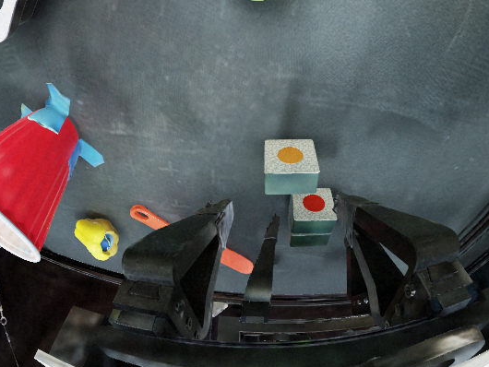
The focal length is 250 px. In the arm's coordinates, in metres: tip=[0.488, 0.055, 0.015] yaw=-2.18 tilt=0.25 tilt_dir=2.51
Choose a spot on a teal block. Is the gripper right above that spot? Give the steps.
Teal block: at (290, 159)
Going straight down, the gripper lands at: (281, 173)
Offset right in the image ≈ 0.007 m
Offset up in the image ≈ 0.000 m
Image right, in the arm's axes = (cos(yaw), sin(yaw)) = (cos(-2.18), sin(-2.18)) = (-0.572, -0.820)
Image up, in the arm's axes = (-sin(yaw), cos(yaw)) = (0.820, -0.572)
Move = offset right * image right + offset up * image up = 0.007 * (-0.572, -0.820) + 0.000 * (0.820, -0.572) = (-0.004, -0.006) m
Target = tip + move = (0.488, 0.055) + (-0.004, -0.006) = (0.484, 0.049) m
Distance to move = sqrt((-0.004)^2 + (-0.006)^2) = 0.007 m
Lined up (within 0.02 m)? 0.007 < 0.02, so yes
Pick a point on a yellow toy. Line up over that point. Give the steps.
Yellow toy: at (95, 236)
Going straight down, the gripper lands at: (281, 173)
Offset right in the image ≈ -0.217 m
Offset up in the image ≈ -0.105 m
Image right, in the arm's axes = (cos(yaw), sin(yaw)) = (cos(-2.18), sin(-2.18)) = (-0.572, -0.820)
Image up, in the arm's axes = (-sin(yaw), cos(yaw)) = (0.820, -0.572)
Move = offset right * image right + offset up * image up = -0.217 * (-0.572, -0.820) + (-0.105) * (0.820, -0.572) = (0.038, 0.238) m
Target = tip + move = (0.488, 0.055) + (0.038, 0.238) = (0.526, 0.293) m
Distance to move = sqrt(0.038^2 + 0.238^2) = 0.241 m
Lined up already (within 0.02 m)? 0.241 >= 0.02, so no
